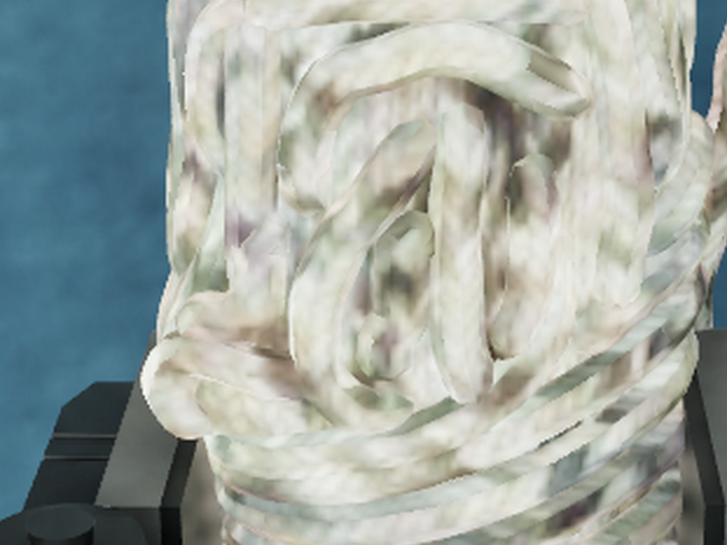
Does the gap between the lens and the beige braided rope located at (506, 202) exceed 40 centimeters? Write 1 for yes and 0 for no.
0
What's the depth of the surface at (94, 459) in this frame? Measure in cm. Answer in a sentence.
From where the picture was taken, the surface at (94, 459) is about 20.6 centimeters away.
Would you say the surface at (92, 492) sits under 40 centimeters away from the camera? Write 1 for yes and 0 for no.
1
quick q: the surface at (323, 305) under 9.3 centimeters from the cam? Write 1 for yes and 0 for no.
0
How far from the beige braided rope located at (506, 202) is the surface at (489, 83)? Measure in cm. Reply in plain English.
Straight-line distance, the surface at (489, 83) to the beige braided rope located at (506, 202): 1.0 centimeters.
